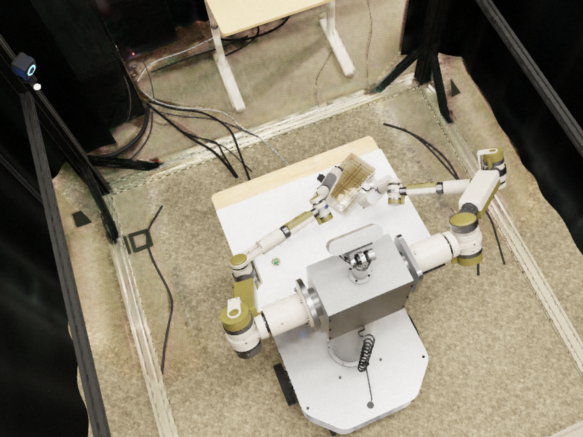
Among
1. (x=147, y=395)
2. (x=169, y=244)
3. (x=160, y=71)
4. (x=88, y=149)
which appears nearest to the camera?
(x=147, y=395)

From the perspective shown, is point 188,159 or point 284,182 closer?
point 284,182

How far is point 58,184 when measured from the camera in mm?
3280

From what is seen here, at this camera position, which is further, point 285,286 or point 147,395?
point 147,395

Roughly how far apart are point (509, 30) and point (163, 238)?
1993 mm

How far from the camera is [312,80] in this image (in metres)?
3.50

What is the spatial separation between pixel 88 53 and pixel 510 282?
2537 millimetres

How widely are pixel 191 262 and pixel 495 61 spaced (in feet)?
6.63

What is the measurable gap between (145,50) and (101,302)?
167.2 centimetres

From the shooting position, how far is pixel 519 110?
3026mm

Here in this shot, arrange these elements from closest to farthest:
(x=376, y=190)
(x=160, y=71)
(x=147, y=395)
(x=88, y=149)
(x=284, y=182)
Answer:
(x=376, y=190) < (x=284, y=182) < (x=147, y=395) < (x=88, y=149) < (x=160, y=71)

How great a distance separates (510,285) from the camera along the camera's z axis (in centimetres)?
284.6

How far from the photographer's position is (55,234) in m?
2.08

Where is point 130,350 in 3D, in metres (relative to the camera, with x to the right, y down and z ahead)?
(-0.796, 0.656, 2.825)

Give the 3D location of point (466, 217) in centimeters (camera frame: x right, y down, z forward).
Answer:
(53.7, -0.3, 171.1)

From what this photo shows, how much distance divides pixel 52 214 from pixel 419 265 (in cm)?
134.4

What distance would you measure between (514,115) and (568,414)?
1.57 metres

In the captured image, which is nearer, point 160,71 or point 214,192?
point 214,192

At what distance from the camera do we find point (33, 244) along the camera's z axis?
8.909 feet

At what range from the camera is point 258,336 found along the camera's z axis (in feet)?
5.38

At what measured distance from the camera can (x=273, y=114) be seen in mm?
3405

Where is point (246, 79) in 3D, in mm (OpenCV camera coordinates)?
(-281, -870, 3535)

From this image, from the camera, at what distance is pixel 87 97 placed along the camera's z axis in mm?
2993
